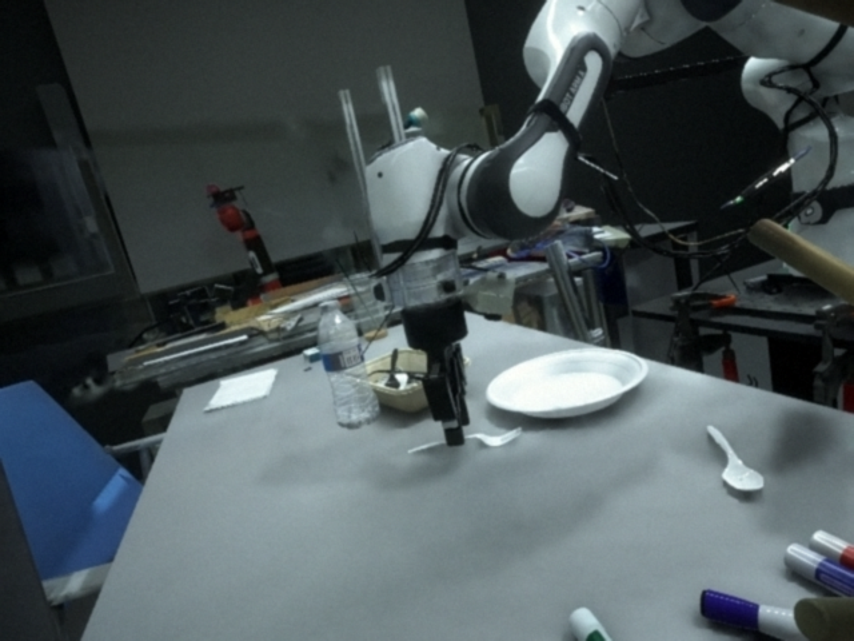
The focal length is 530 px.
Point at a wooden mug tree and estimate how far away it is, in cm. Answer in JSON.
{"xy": [782, 238], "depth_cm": 22.4}
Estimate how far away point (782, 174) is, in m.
0.690
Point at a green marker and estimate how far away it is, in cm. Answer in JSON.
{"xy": [581, 628], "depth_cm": 34.6}
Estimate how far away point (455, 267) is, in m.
0.606
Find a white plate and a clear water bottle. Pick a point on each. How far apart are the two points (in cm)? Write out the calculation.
White plate: at (531, 381), depth ≈ 83.1 cm
Clear water bottle: at (351, 367), depth ≈ 78.8 cm
Offset across the image ≈ 27.7 cm
Depth offset = 83.1 - 78.8 = 4.3 cm
Total distance = √(offset across the image² + depth offset²) = √(27.7² + 4.3²) = 28.0 cm
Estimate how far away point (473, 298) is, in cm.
57.6
